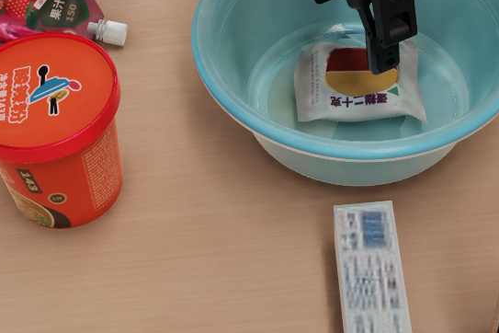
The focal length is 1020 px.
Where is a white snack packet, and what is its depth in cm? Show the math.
Location: (345, 78)
Edges: (294, 83), (417, 81)
Apparent span = sqrt((417 - 294)^2 + (83 - 81)^2) = 123 px
Physical span ≈ 9.5 cm
Distance = focal length * physical span / apparent span = 1020 * 9.5 / 123 = 78.8 cm
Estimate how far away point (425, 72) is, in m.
0.821
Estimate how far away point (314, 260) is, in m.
0.724
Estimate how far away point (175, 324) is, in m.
0.705
